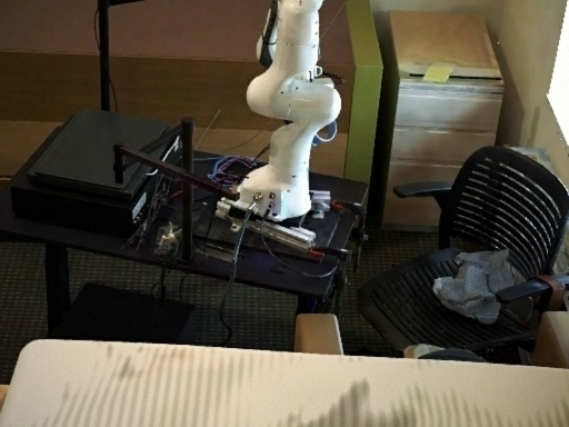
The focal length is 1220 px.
Q: Estimate depth: the striped shirt at (463, 295). Give it in feet. No need to be exact.
A: 12
Q: Could you estimate how far the brown strap at (560, 291) is from the camera? Give it in feet. No need to be exact.
A: 11
Q: Guess how far the black office chair at (397, 335) is from the lens. Give it in feet. No need to be exact.
A: 12
